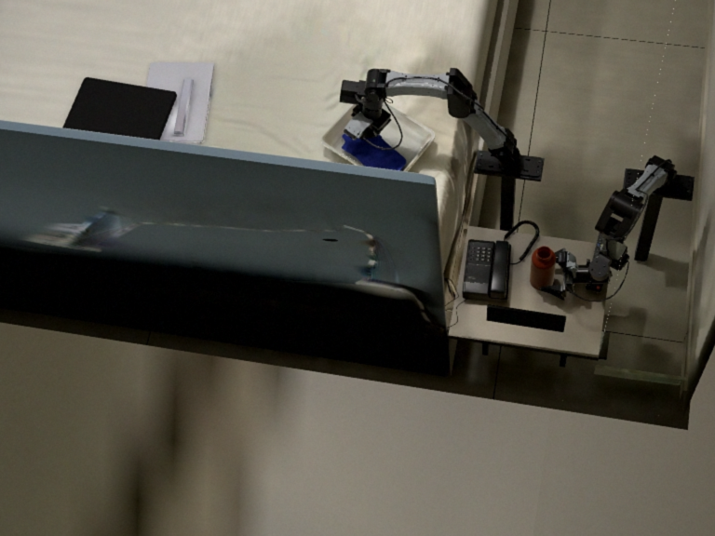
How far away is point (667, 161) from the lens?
3682mm

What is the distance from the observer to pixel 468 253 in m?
3.85

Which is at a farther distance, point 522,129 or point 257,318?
point 522,129

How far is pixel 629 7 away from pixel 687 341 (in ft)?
4.65

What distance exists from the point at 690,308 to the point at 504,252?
0.71 m

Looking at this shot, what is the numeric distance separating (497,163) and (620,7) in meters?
1.21

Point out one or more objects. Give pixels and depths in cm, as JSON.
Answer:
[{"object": "telephone handset", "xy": [504, 247], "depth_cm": 382.7}, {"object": "red water bottle", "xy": [541, 263], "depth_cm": 366.8}, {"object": "grey bar", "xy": [182, 118], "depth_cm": 396.2}]

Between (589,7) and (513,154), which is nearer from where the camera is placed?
(513,154)

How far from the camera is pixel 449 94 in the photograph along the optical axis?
3.51 metres

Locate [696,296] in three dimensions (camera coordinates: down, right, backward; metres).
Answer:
(0.091, 1.092, -3.985)

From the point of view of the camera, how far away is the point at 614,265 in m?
3.70

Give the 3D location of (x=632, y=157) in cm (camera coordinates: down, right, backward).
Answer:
(-39.4, 98.2, -442.1)

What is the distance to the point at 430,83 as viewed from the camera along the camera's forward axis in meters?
3.53

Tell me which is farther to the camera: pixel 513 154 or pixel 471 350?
pixel 471 350

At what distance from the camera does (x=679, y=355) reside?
407.2 cm

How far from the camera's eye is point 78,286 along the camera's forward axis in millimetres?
4039

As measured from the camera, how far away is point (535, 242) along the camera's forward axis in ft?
12.75

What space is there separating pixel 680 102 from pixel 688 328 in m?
0.94
